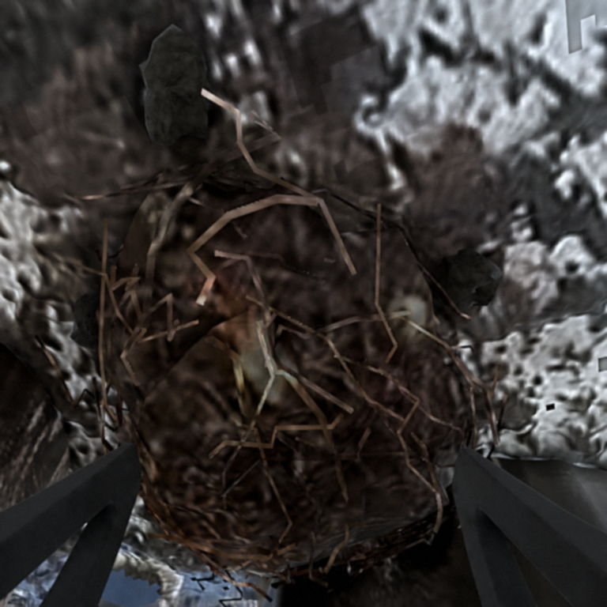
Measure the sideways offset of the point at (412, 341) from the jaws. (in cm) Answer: 3.1 centimeters to the right
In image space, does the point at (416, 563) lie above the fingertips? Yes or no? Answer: No
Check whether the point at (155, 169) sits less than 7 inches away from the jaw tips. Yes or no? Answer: Yes
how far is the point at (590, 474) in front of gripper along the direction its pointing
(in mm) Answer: 39 millimeters
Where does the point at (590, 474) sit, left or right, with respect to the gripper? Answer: Right
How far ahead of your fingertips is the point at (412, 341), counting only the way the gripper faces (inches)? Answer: 0.4 inches
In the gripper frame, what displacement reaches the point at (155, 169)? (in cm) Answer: 4.2 centimeters to the left, 7.6 centimeters up and 3.3 centimeters forward
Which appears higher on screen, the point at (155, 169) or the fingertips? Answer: The point at (155, 169)
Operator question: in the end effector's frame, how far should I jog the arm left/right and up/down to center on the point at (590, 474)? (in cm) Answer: 11.7 centimeters to the right and 4.0 centimeters down
